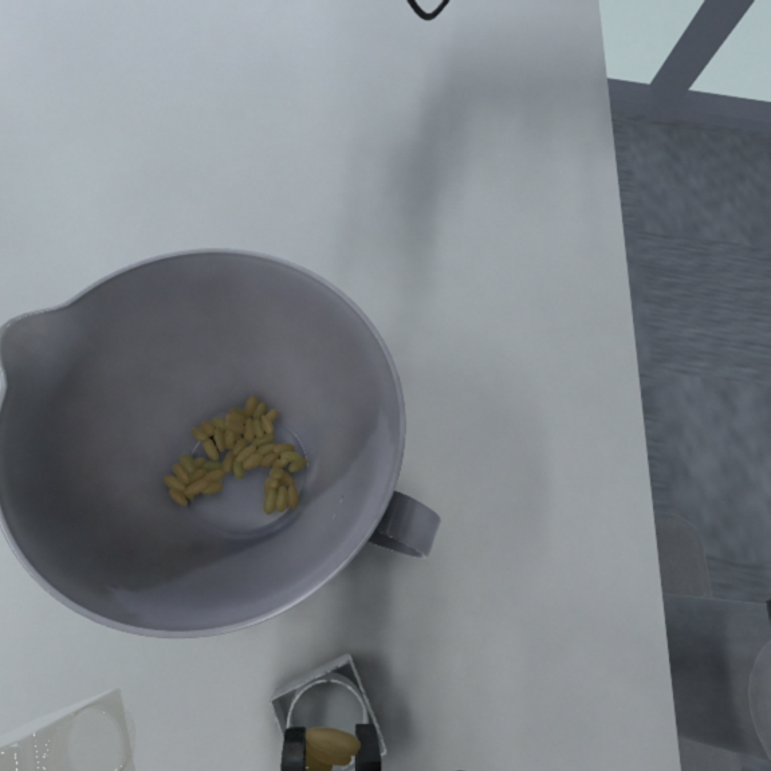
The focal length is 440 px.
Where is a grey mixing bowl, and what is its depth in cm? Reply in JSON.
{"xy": [113, 406], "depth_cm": 29.9}
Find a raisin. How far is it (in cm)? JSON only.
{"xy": [341, 743], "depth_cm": 15.5}
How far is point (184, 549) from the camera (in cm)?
30.3
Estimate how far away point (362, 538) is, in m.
0.21
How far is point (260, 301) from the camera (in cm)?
28.8
